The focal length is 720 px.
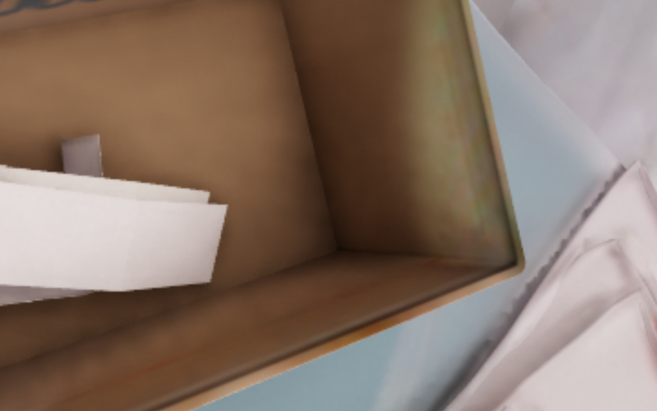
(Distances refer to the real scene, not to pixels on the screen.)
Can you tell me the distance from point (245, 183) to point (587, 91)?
630 mm

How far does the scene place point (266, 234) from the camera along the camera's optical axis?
13.00 inches

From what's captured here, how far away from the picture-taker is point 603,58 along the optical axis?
869 mm

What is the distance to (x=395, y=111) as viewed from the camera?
0.955 feet

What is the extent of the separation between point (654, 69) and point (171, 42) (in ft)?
2.121

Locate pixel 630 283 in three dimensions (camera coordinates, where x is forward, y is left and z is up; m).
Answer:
(0.426, -0.162, -0.043)

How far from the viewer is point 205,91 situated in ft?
1.037

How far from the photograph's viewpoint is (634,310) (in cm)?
40.6

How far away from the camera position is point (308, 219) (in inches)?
13.46

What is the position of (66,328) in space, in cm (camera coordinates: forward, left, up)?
(28.0, 10.7, -5.0)

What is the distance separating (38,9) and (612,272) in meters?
0.327

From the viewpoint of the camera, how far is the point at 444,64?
264 millimetres

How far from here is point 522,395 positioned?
1.209ft

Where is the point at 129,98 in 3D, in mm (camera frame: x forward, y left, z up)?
(297, 85, 45)

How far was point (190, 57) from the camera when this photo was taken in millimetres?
313

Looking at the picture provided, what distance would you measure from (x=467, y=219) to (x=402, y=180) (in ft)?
0.116

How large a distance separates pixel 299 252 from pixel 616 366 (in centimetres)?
17.8
